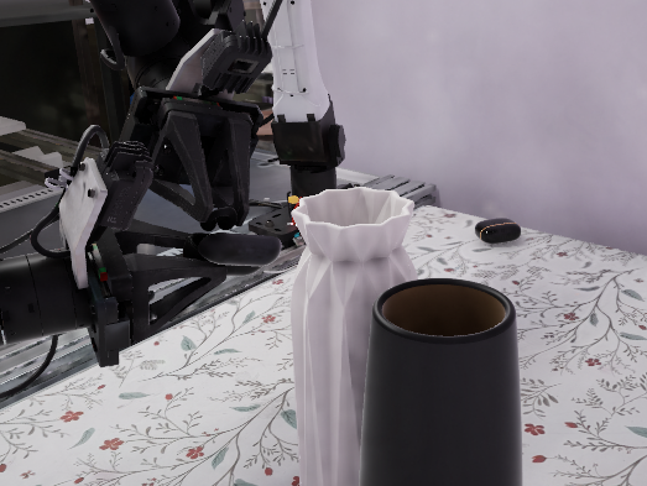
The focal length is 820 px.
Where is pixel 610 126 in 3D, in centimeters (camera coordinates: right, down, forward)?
(36.2, -14.6, 104.6)

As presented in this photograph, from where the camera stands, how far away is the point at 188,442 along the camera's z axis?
0.672 meters

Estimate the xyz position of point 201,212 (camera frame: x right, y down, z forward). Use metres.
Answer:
(-0.085, -0.022, 0.567)

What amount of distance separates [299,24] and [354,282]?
1.856 feet

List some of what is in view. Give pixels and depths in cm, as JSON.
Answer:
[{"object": "black tall vase", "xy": [413, 409], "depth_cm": 39.7}, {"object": "small black earbud case", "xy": [491, 228], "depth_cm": 102.4}]

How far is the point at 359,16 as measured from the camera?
126.4cm

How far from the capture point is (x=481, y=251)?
3.326ft

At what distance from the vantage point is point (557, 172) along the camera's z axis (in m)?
1.116

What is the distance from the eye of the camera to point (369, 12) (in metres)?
1.249

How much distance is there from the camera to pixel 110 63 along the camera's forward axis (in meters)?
0.637

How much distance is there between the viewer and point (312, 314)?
1.563 feet

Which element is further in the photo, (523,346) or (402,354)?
(523,346)

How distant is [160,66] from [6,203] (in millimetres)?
714

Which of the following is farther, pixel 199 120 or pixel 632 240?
pixel 632 240

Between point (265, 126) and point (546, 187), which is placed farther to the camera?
point (265, 126)

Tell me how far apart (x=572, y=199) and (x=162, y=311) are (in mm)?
710

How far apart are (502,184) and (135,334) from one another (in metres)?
0.742

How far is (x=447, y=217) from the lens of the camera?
112.9cm
